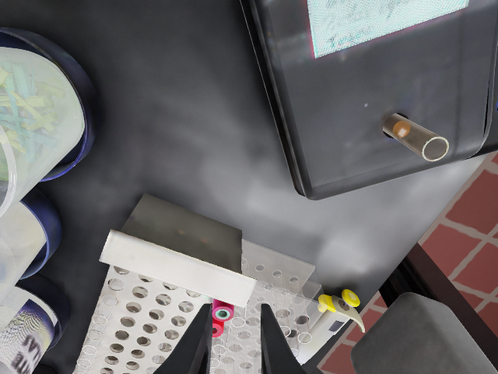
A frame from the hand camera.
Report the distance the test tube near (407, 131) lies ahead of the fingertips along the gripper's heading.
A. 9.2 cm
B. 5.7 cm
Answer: B. 5.7 cm
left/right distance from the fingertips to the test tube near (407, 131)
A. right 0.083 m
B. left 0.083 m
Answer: A. right 0.083 m
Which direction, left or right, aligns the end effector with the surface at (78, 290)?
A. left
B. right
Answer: A. left
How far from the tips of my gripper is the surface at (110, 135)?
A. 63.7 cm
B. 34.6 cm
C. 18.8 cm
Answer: C. 18.8 cm
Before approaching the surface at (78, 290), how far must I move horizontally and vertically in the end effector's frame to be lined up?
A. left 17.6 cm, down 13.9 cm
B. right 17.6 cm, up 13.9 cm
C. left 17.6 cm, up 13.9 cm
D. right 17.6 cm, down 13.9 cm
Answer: A. left 17.6 cm, down 13.9 cm
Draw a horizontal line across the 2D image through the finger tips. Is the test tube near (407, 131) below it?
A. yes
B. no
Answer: B. no
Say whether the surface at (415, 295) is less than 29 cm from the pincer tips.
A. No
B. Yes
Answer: A. No
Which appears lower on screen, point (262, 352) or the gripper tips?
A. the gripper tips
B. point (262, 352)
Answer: B. point (262, 352)
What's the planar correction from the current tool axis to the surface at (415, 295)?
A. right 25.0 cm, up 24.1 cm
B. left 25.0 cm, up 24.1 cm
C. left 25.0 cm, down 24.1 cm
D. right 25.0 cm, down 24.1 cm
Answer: D. right 25.0 cm, down 24.1 cm
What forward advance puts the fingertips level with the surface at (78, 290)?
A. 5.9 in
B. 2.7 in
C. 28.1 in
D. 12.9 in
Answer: A. 5.9 in
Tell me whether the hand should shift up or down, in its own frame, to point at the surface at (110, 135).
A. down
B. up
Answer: B. up
